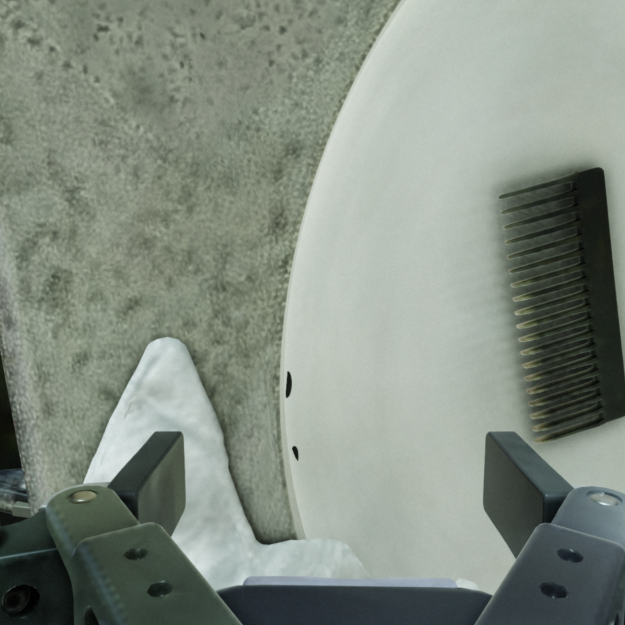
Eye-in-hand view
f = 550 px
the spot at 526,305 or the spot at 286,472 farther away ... the spot at 526,305
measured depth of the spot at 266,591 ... 7.4 cm
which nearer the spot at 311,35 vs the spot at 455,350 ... the spot at 311,35
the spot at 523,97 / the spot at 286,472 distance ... 21.7 cm
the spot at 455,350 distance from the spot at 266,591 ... 25.8 cm
